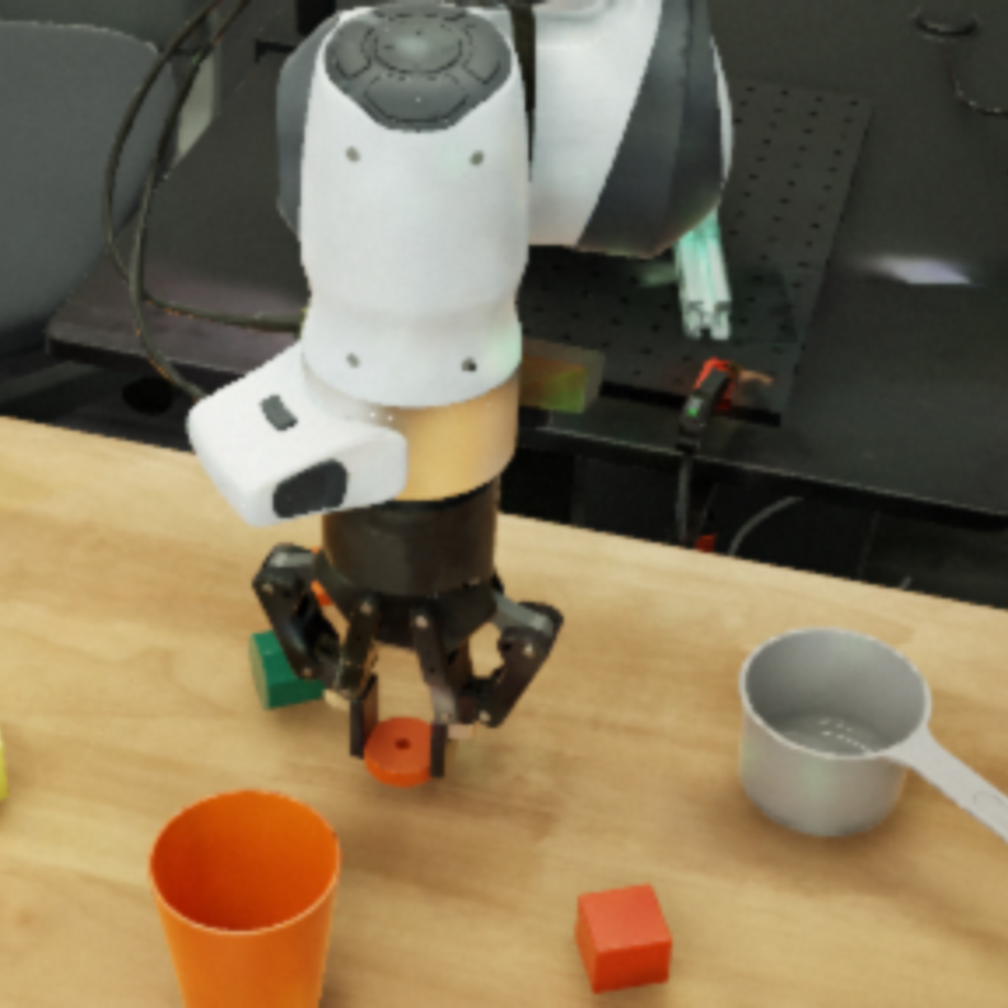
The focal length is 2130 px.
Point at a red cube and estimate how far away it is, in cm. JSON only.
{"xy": [628, 953], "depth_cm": 88.9}
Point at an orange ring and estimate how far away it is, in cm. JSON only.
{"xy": [393, 736], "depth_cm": 98.8}
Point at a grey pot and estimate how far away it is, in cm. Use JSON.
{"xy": [810, 778], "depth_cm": 94.7}
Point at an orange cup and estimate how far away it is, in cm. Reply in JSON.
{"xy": [267, 946], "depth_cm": 82.4}
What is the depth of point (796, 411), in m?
1.269
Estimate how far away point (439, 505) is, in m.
0.859
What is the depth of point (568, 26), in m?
0.857
